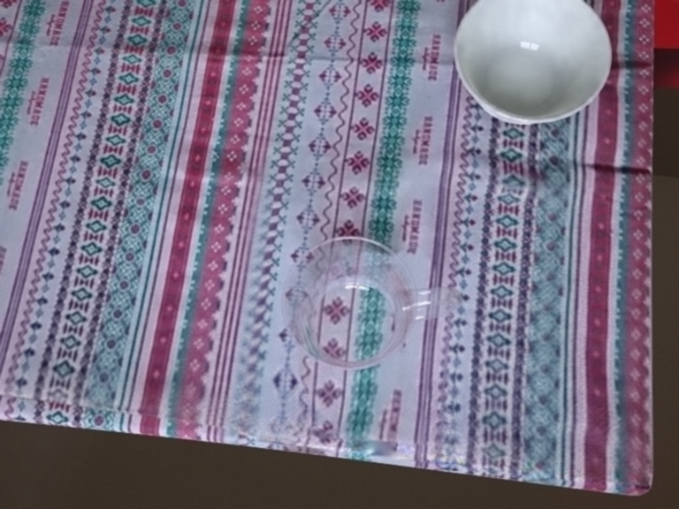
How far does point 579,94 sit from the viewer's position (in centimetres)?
47.0

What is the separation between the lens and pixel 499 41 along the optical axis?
50.9 centimetres

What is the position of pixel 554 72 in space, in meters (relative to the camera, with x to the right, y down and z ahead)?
(0.164, -0.138, 0.507)

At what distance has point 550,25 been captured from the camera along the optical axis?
49.5 centimetres

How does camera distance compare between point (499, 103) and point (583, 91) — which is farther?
point (499, 103)

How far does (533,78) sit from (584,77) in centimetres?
4.3

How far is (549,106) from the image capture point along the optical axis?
49.9 centimetres

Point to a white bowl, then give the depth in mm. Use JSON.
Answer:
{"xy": [545, 59], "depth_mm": 510}

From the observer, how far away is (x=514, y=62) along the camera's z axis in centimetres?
51.4

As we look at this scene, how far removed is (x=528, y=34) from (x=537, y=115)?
0.065 m

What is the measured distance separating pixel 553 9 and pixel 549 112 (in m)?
0.074

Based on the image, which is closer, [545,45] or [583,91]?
[583,91]

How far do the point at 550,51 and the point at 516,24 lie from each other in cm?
3.3

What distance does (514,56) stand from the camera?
51.4cm

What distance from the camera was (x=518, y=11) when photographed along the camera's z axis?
0.491m

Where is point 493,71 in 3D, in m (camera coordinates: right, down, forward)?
(0.118, -0.141, 0.513)

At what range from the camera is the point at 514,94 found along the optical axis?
0.508 m

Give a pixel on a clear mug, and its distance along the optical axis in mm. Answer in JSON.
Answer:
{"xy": [370, 299], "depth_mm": 469}

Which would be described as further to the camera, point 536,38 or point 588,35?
point 536,38
